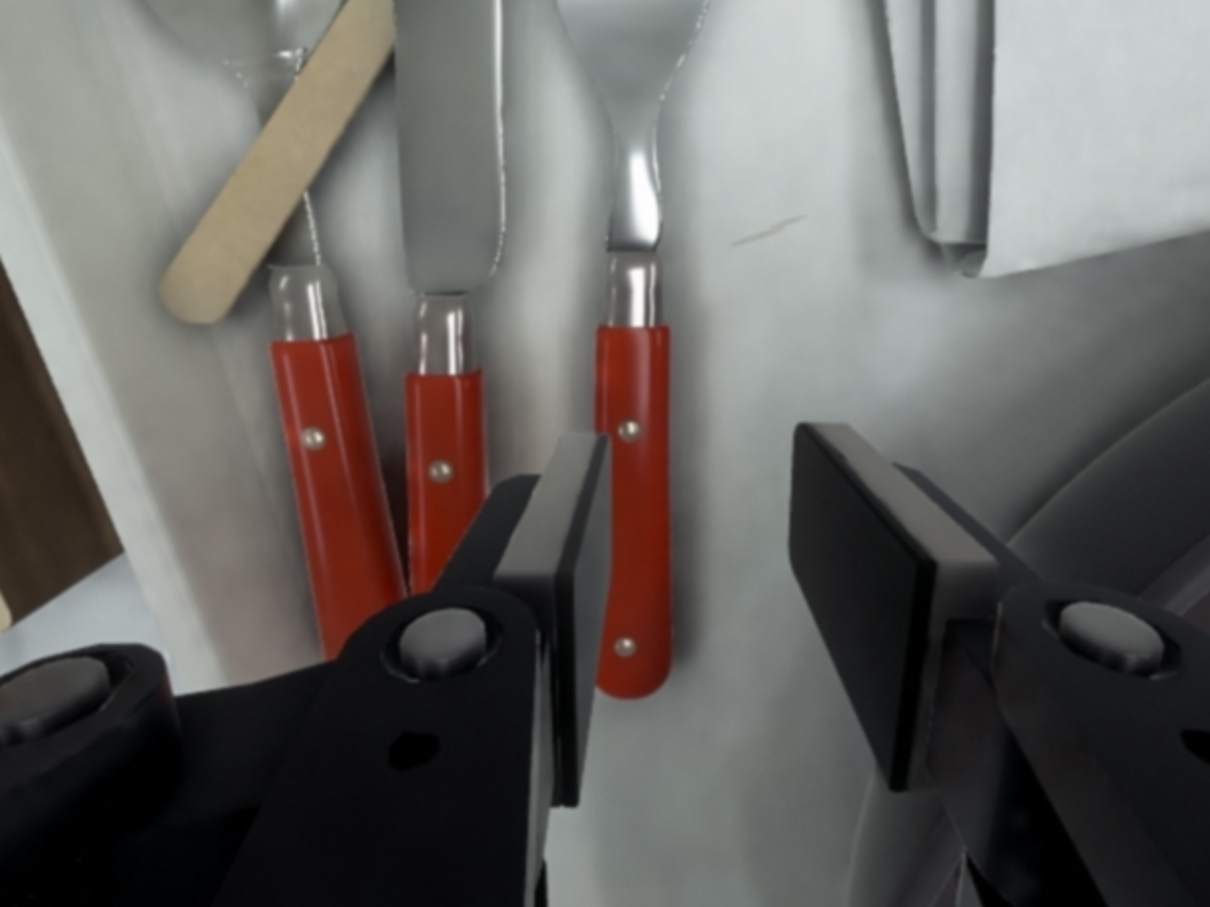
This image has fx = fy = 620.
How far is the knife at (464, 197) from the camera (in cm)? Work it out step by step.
Physical size ≈ 1.9 cm
Endpoints: (401, 200), (506, 196)
Size in pixels = √((506 − 401)² + (200 − 196)²) = 105 px
Distance = focal length × physical size / size in pixels = 620 × 1.9 / 105 = 11.2 cm
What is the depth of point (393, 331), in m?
0.128
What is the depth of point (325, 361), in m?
0.118
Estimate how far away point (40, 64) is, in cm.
10.2
